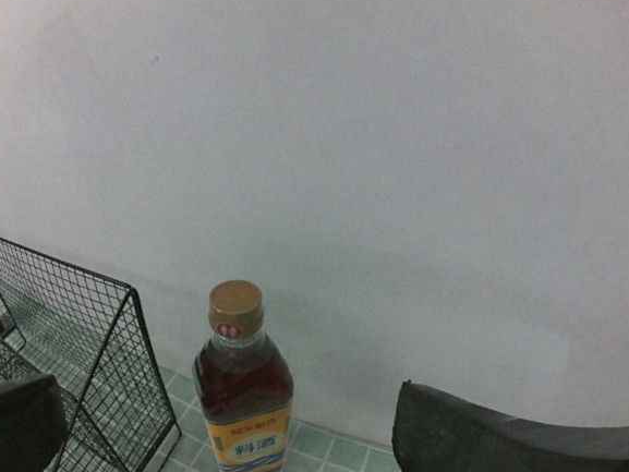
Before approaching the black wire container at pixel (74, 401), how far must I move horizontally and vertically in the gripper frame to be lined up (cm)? 12.7 centimeters to the left; 6.4 centimeters down
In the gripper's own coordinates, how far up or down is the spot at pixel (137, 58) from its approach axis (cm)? 19.6 centimeters up
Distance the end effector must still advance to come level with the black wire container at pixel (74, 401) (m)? 0.111 meters
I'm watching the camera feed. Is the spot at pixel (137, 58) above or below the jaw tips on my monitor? Above
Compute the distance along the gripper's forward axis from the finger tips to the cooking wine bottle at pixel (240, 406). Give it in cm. 13.0 centimeters
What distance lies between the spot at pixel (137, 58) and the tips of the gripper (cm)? 26.3 centimeters
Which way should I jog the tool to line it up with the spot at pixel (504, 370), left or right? Right
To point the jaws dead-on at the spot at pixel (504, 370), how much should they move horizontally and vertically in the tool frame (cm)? 22.2 centimeters to the right; 6.1 centimeters down
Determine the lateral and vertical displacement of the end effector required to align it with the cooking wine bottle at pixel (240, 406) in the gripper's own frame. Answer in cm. 0.7 centimeters to the left; 6.6 centimeters down
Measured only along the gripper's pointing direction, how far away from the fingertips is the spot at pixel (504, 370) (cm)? 15.0 centimeters
